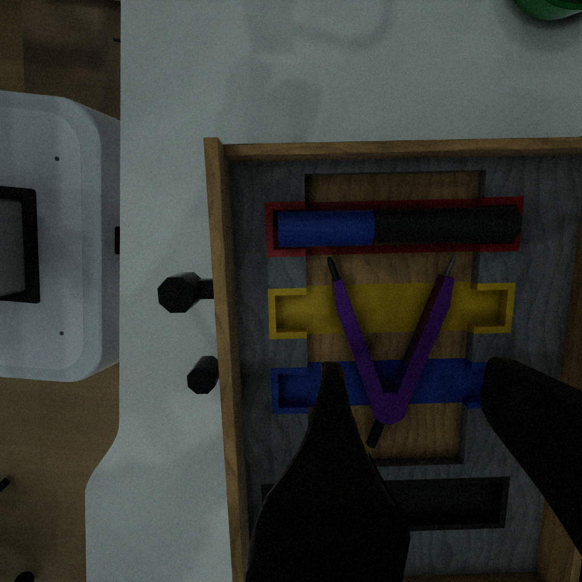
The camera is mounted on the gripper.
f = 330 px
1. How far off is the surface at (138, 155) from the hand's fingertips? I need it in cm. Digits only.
20.2
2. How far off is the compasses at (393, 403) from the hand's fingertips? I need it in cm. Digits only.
3.3
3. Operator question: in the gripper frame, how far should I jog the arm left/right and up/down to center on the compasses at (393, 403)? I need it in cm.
right by 0.4; down by 2.6
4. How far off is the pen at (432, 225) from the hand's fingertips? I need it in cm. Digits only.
6.0
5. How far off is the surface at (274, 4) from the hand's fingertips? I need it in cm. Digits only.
22.1
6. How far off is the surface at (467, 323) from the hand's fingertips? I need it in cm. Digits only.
5.1
